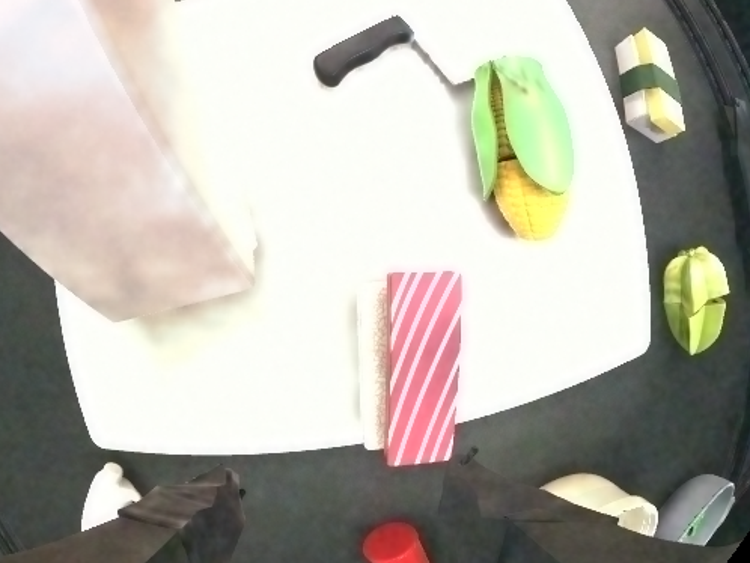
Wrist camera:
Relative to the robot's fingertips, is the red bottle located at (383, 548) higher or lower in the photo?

lower

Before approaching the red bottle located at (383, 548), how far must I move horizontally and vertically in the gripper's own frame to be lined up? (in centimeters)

2.2 cm right, then 9.4 cm down

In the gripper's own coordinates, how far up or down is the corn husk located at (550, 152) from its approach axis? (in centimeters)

9.5 cm up

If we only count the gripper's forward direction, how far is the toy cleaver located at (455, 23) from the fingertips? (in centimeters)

~7.3 cm

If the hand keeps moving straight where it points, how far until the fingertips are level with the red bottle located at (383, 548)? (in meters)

~0.067 m

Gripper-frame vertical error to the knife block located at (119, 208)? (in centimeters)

6.8 cm up

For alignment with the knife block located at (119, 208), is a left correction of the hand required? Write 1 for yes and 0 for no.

1

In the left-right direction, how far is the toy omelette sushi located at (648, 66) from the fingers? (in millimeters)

199 mm right

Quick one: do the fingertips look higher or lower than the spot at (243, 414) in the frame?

lower

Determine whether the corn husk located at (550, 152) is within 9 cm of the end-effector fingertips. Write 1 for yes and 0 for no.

0

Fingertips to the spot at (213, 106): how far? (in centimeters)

~13.4 cm

